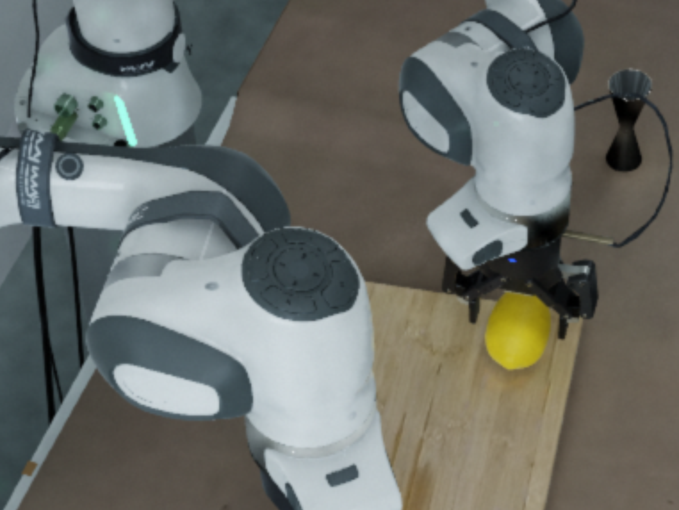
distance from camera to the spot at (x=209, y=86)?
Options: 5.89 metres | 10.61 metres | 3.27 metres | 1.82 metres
3.27 metres

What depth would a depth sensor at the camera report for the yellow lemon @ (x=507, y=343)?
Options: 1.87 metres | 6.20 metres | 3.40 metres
1.87 metres

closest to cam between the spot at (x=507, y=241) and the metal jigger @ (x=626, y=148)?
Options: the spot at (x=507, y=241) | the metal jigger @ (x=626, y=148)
the spot at (x=507, y=241)

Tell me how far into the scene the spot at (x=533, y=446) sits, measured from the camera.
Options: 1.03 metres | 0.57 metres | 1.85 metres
1.85 metres

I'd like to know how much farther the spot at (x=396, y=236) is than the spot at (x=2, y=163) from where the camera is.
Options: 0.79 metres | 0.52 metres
0.79 metres

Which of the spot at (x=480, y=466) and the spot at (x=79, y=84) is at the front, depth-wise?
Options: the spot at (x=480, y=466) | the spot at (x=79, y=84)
the spot at (x=480, y=466)

